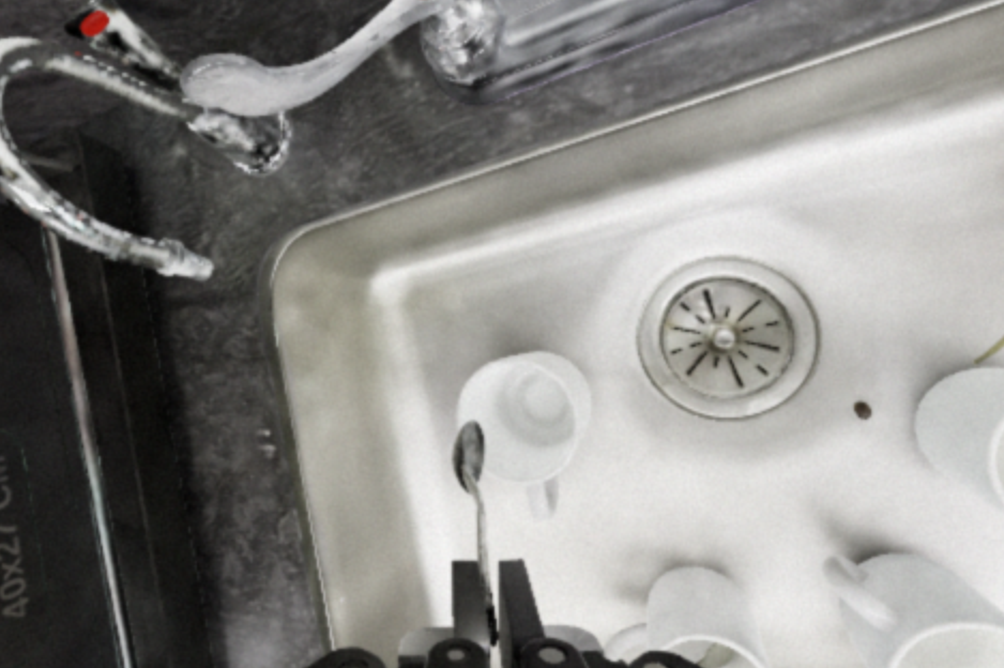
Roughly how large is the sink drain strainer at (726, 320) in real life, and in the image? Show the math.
Real size: about 8.5 cm
Opposite edges: (726, 278), (726, 397)
Apparent size = 397 - 278 = 119 px
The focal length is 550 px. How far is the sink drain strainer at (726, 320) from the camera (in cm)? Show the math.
Depth = focal length * real size / apparent size = 550 * 8.5 / 119 = 39.3 cm
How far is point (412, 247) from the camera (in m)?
0.431
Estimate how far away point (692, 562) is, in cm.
38.4
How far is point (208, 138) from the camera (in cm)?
29.3
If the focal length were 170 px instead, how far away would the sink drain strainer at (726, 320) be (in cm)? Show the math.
Depth = focal length * real size / apparent size = 170 * 8.5 / 119 = 12.1 cm
